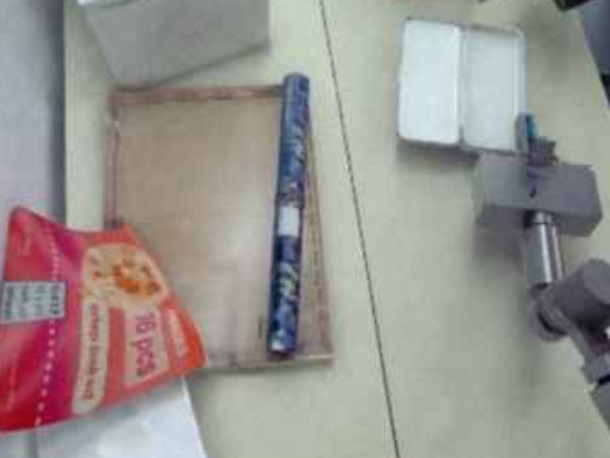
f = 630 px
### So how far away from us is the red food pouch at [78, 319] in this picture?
About 68.8cm

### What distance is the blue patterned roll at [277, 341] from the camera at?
About 73.7cm

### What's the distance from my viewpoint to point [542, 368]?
About 79.0cm

